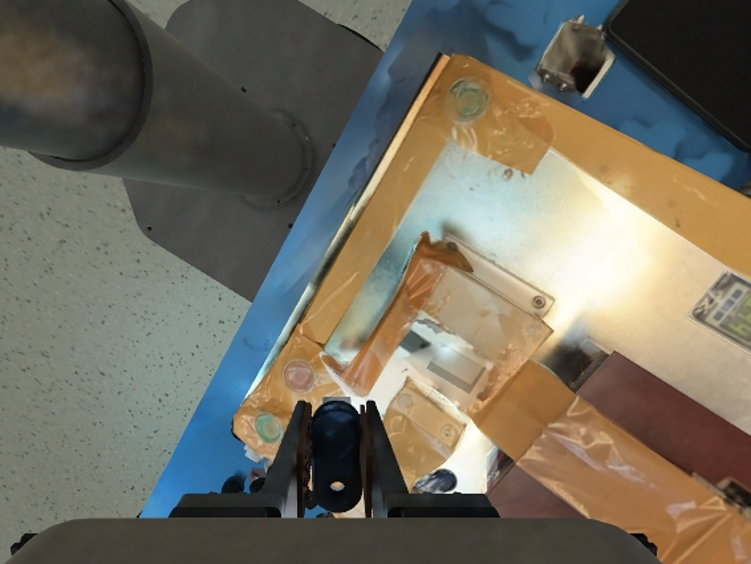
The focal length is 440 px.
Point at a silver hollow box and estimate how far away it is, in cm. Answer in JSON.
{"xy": [580, 49], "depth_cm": 37.6}
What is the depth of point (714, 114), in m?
0.367
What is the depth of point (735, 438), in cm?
20.2
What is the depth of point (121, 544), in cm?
9.1
